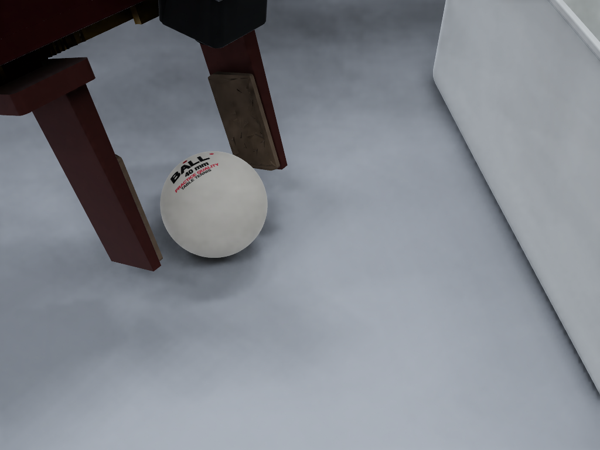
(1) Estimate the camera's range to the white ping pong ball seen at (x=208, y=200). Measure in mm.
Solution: roughly 249 mm
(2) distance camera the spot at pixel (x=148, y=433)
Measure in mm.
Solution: roughly 221 mm
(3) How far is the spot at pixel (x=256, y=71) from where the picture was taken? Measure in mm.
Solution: roughly 263 mm
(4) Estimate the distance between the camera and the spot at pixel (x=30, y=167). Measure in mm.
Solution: roughly 305 mm
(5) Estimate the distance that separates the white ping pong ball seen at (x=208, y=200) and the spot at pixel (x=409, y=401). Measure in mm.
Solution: roughly 97 mm
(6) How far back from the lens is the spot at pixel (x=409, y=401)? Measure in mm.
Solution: roughly 239 mm
